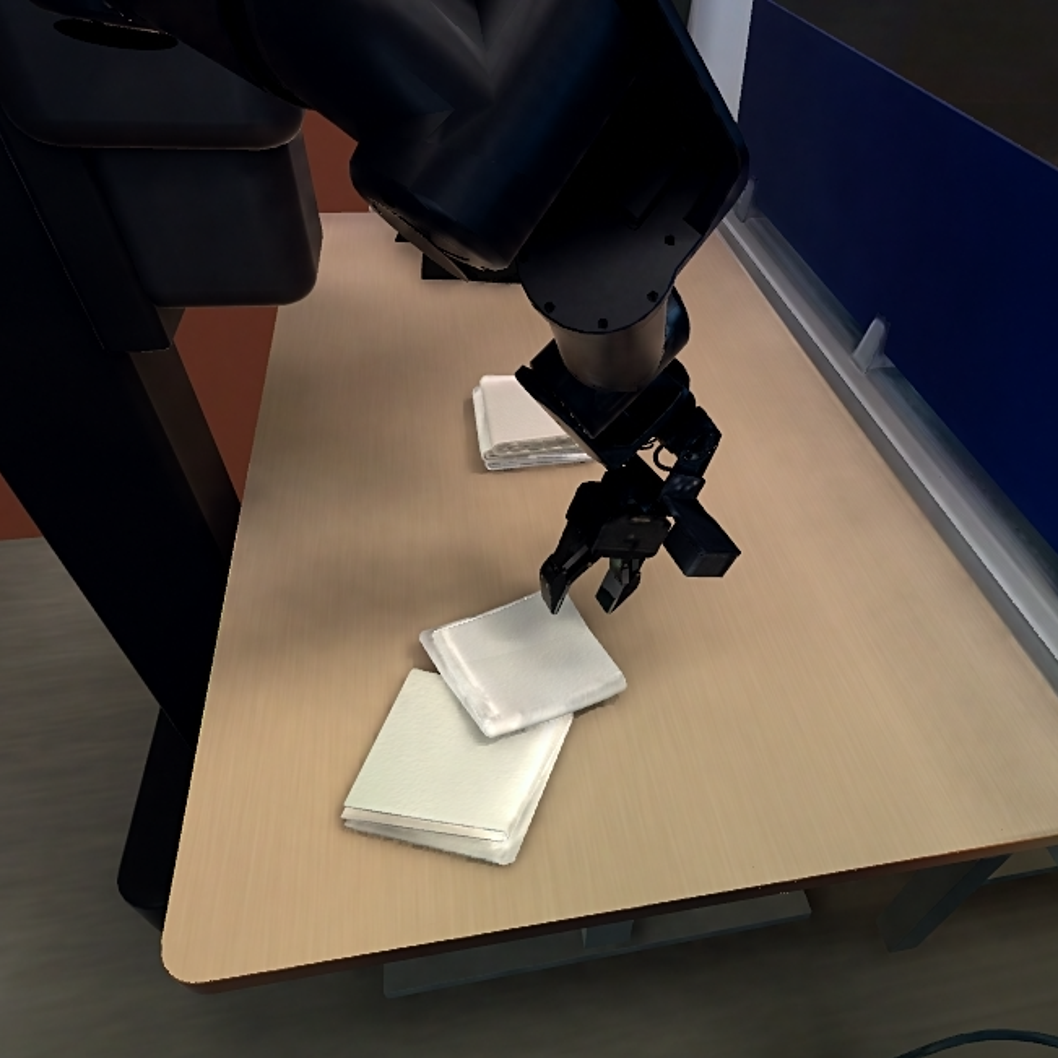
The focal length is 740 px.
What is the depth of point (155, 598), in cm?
96.1
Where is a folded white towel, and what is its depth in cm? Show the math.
Position in the image: (529, 646)
Edges: (450, 688), (594, 638)
Apparent span = √((594 − 450)² + (688 − 638)²) = 152 px
Real span ≈ 15.9 cm
Depth = focal length × real span ÷ apparent span = 740 × 15.9 ÷ 152 = 77.4 cm
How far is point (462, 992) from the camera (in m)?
1.256
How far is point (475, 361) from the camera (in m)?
1.203
